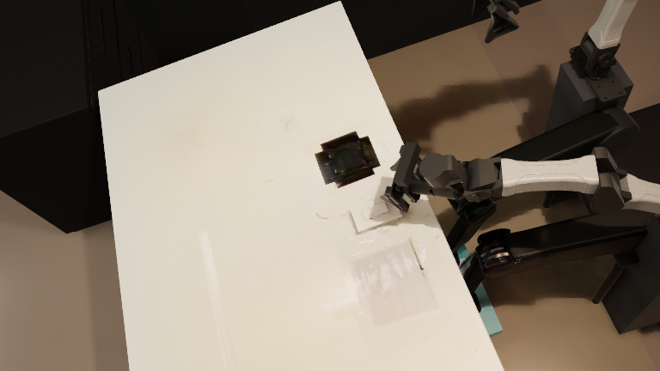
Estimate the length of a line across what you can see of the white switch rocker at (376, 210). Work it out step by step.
Real size ≈ 5.9 cm
Edges: (363, 216), (386, 206)
Apparent size = √((386 − 363)² + (216 − 206)²) = 25 px
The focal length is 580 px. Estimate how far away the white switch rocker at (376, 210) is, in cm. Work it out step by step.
Distance from the camera = focal length × real size / apparent size = 580 × 5.9 / 25 = 136.9 cm
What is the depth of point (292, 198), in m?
1.49
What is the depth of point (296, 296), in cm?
136.9
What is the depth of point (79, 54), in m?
1.99
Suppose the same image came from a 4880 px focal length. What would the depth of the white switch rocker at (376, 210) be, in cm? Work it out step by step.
Distance from the camera = focal length × real size / apparent size = 4880 × 5.9 / 25 = 1151.7 cm
